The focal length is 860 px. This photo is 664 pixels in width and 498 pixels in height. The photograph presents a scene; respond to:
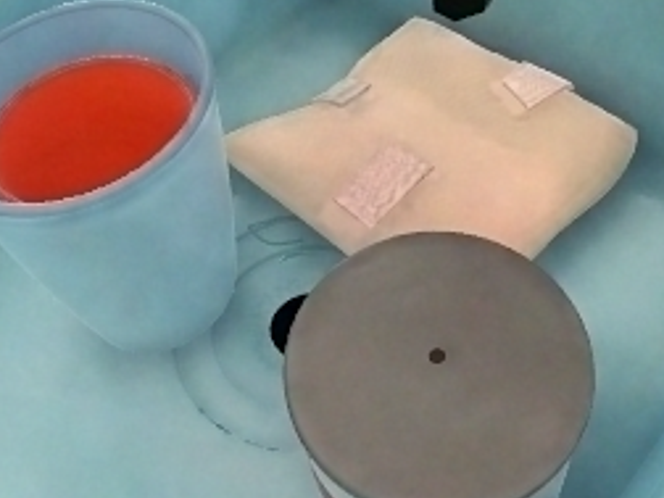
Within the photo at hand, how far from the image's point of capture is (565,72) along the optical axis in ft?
0.728

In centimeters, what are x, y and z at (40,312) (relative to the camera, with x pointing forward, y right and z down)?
(21.0, -6.9, 1.5)

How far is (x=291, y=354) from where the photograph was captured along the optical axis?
5.16 inches

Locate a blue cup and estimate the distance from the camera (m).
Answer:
[146, 280], 0.165 m

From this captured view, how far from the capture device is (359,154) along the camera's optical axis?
0.203 meters

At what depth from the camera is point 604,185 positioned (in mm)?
201

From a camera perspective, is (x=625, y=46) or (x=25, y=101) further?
(x=625, y=46)

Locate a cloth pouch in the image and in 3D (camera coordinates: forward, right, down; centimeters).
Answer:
(433, 104), at (21.2, 2.5, -3.6)

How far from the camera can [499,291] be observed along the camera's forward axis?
0.133 m

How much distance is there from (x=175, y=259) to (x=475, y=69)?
0.094 m

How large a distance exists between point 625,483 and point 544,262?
0.179 ft

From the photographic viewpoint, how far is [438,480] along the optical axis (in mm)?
118

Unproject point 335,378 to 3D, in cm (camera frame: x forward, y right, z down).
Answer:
(12.8, 0.1, 1.9)

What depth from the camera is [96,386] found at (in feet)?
0.650

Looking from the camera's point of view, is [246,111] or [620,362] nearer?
[620,362]

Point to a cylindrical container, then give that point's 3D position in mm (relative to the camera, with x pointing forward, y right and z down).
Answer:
(428, 367), at (127, 14, 17)

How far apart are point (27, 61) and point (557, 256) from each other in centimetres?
12.5

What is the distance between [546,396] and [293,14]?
16.9 centimetres

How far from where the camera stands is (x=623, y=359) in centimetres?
18.7

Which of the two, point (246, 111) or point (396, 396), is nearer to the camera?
point (396, 396)
